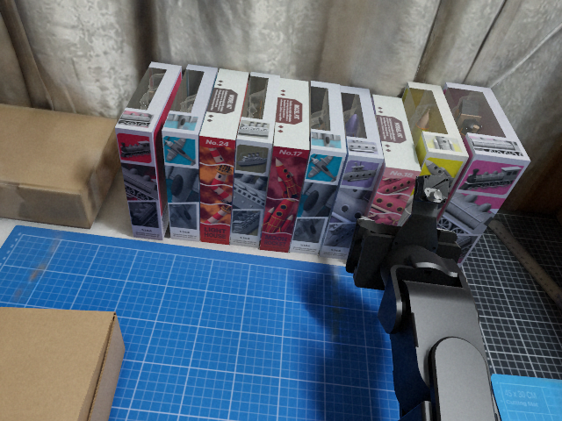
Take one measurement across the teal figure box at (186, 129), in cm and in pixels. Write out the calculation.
Actual size ≈ 23.2 cm
Endpoints: (175, 239), (193, 64)
Apparent size = √((193 - 175)² + (239 - 64)²) = 176 px
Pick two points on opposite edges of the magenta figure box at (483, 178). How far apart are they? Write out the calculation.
Actual size ≈ 19.4 cm
Endpoints: (481, 236), (488, 87)
Apparent size = √((488 - 481)² + (236 - 87)²) = 149 px
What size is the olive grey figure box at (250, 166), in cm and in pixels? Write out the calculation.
Actual size ≈ 23.3 cm
Endpoints: (241, 246), (262, 73)
Apparent size = √((262 - 241)² + (246 - 73)²) = 174 px
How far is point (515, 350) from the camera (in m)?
0.55
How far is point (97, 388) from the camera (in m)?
0.39
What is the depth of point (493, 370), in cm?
52.2
